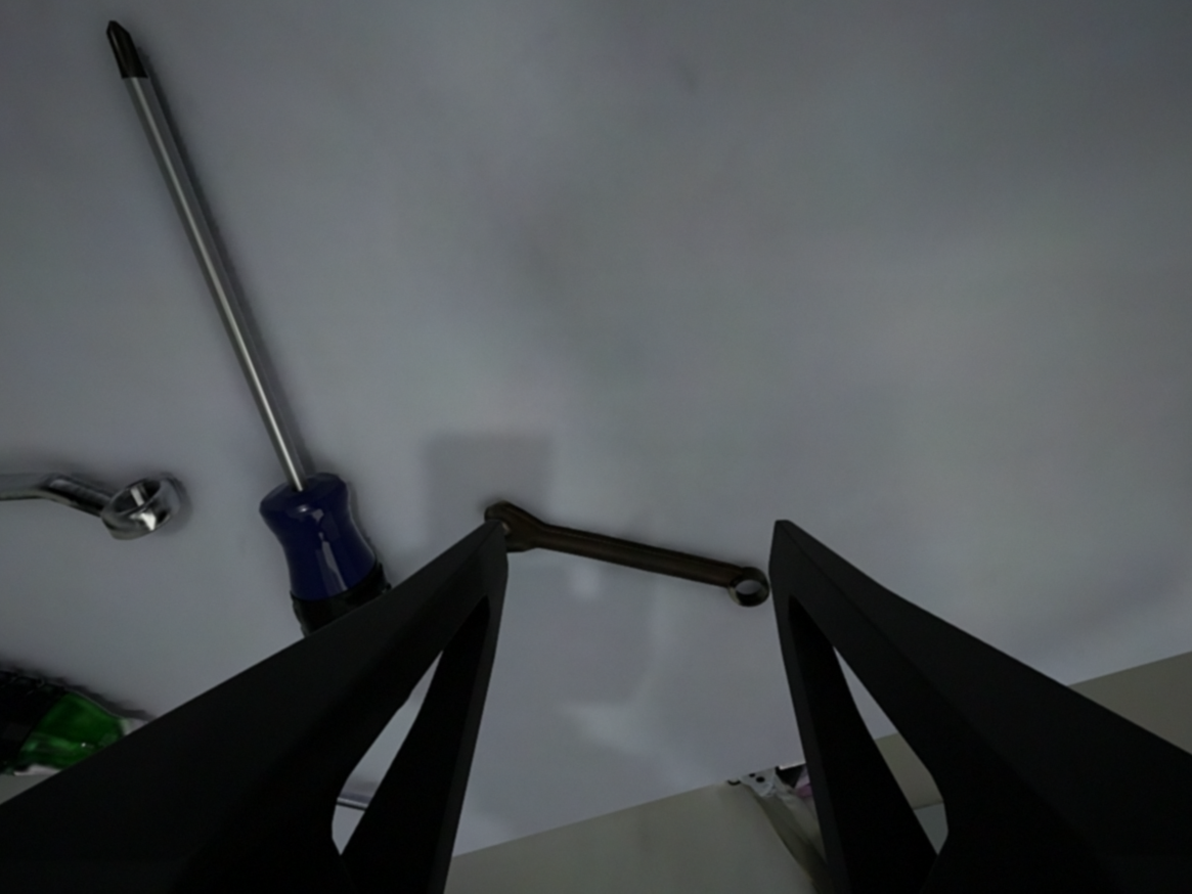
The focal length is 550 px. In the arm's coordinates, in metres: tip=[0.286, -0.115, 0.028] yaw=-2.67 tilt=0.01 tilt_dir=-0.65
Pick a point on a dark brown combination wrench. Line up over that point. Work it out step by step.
Dark brown combination wrench: pixel (516, 536)
Spot straight below the gripper: (638, 366)
Error right in the picture ~ -0.051 m
Error up in the picture ~ -0.074 m
Picture right, in the arm's axes = (cos(yaw), sin(yaw)) = (cos(-2.67), sin(-2.67)) = (-0.891, -0.454)
Picture up, in the arm's axes = (-sin(yaw), cos(yaw)) = (0.454, -0.891)
Move = error right * picture right + error up * picture up = -0.051 * (-0.891, -0.454) + (-0.074) * (0.454, -0.891) = (0.012, 0.089) m
Goal = tip + move = (0.286, -0.115) + (0.012, 0.089) = (0.298, -0.026) m
Length of the move = sqrt(0.012**2 + 0.089**2) = 0.090 m
Lined up before the move (within 0.02 m)? 0.090 >= 0.02, so no
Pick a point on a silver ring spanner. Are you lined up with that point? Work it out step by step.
Silver ring spanner: pixel (152, 503)
Spot straight below the gripper: (638, 366)
Error right in the picture ~ -0.183 m
Error up in the picture ~ -0.049 m
Picture right, in the arm's axes = (cos(yaw), sin(yaw)) = (cos(-2.67), sin(-2.67)) = (-0.891, -0.454)
Picture up, in the arm's axes = (-sin(yaw), cos(yaw)) = (0.454, -0.891)
Move = error right * picture right + error up * picture up = -0.183 * (-0.891, -0.454) + (-0.049) * (0.454, -0.891) = (0.141, 0.127) m
Goal = tip + move = (0.286, -0.115) + (0.141, 0.127) = (0.427, 0.012) m
Length of the move = sqrt(0.141**2 + 0.127**2) = 0.190 m
Lined up (within 0.02 m)? 0.190 >= 0.02, so no
